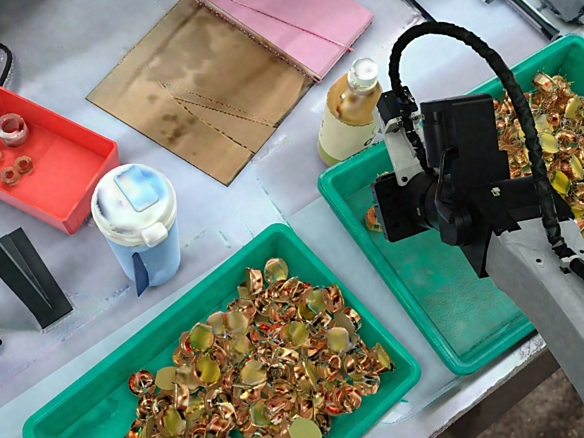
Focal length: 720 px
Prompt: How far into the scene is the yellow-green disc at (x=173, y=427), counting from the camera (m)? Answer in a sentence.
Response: It's about 0.774 meters away.

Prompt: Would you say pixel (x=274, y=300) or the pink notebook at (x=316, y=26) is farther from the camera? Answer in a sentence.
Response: The pink notebook at (x=316, y=26) is farther.

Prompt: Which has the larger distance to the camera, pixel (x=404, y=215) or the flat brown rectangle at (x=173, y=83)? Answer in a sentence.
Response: The flat brown rectangle at (x=173, y=83) is farther.

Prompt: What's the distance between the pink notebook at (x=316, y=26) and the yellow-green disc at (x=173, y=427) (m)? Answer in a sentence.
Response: It's about 0.584 meters.

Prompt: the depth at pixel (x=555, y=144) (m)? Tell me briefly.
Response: Depth: 0.912 meters.

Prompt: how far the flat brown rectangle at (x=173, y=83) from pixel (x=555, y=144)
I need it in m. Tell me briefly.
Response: roughly 0.508 meters

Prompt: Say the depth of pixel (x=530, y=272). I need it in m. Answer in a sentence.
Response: Its depth is about 0.513 meters.

